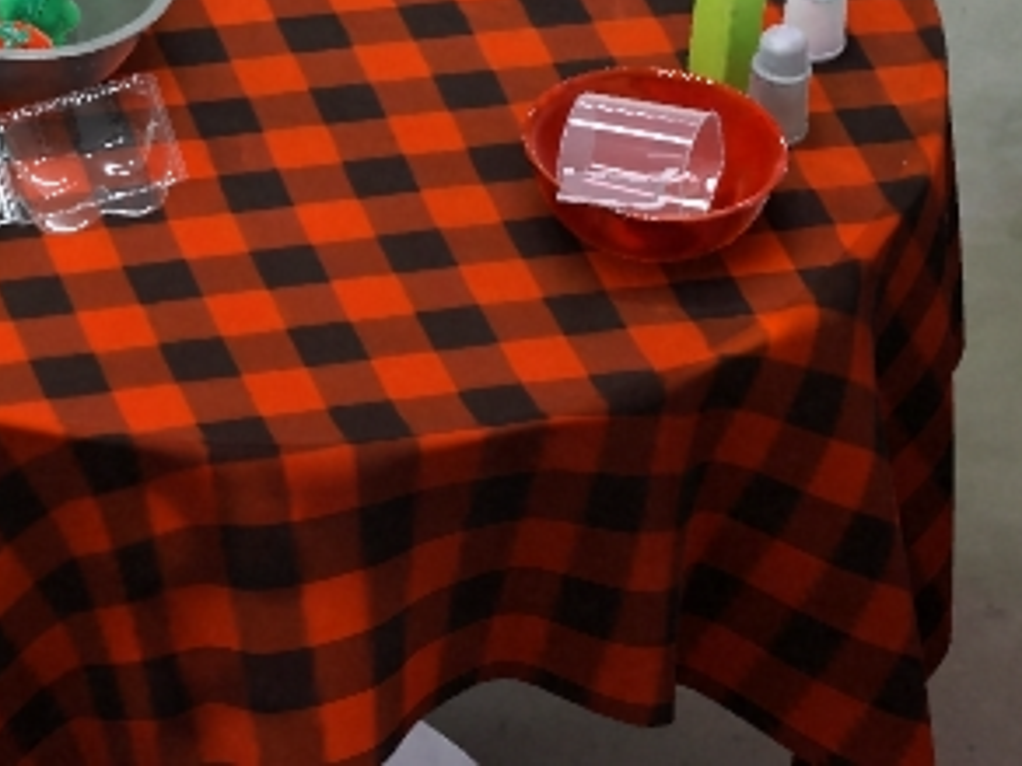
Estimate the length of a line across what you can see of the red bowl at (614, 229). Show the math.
Actual size ≈ 15.6 cm
Opposite edges: (532, 164), (786, 164)
Size in pixels = 786 - 532 = 254 px
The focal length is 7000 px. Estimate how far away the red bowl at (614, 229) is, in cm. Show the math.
Depth = focal length × actual size / size in pixels = 7000 × 15.6 / 254 = 429.9 cm
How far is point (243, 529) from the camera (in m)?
4.112
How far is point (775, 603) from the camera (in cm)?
433.6
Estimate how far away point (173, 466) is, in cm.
410.7
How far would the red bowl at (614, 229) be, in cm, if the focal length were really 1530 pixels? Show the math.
Depth = focal length × actual size / size in pixels = 1530 × 15.6 / 254 = 94.0 cm
